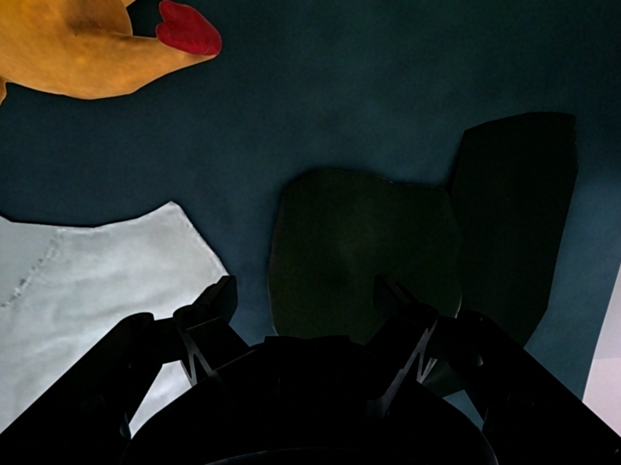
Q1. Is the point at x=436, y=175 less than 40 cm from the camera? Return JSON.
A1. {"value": true}

